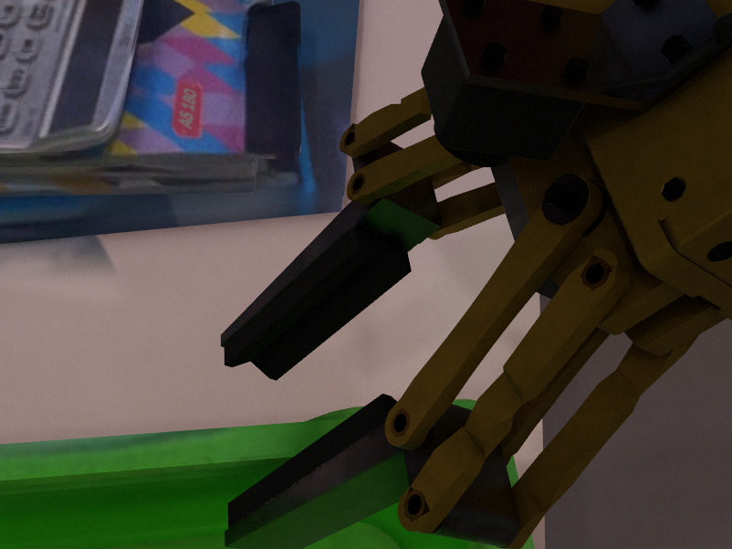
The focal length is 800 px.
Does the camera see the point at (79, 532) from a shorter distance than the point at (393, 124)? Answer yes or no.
No.
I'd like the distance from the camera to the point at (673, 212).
Approximately 13.1 cm.
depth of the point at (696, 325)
Approximately 15.2 cm.
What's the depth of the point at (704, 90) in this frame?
Approximately 13.4 cm.
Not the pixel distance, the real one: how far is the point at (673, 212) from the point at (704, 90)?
Approximately 2.2 cm.
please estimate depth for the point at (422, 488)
Approximately 16.2 cm.
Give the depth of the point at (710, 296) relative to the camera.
Approximately 14.1 cm.
